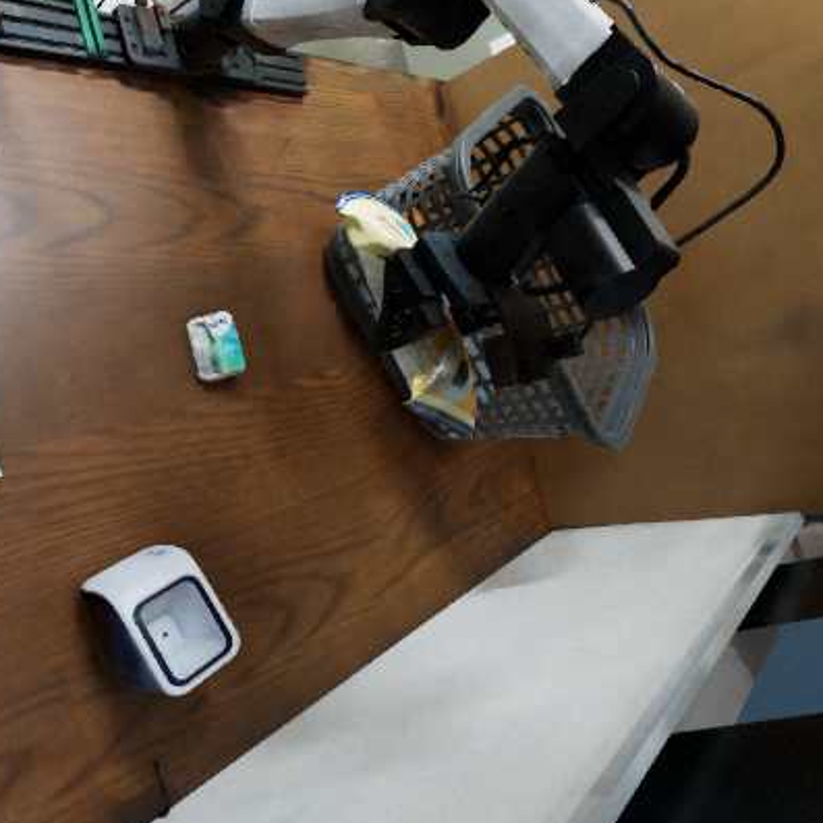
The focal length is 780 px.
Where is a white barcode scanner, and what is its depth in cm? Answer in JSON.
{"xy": [154, 614], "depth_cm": 70.2}
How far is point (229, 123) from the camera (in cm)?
98.9
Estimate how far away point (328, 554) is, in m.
0.935
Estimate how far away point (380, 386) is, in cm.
108.3
